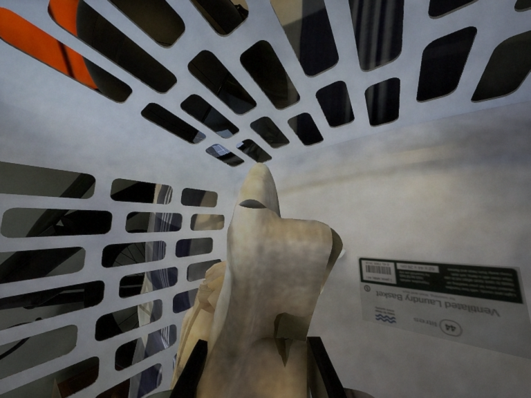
Along the approach direction, how far must the gripper still advance to reach the white laundry basket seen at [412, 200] (centimetres)? Digits only. 7.1
Q: lateral offset of the white laundry basket from the end effector's fingertips. I need it in centimetres. Digits only. Positive means right. +13.8
In the wrist-mounted camera's picture, how far above or below the tool's aim does the white laundry basket appear (centimetres)? Digits only. Count down as positive. -8.4
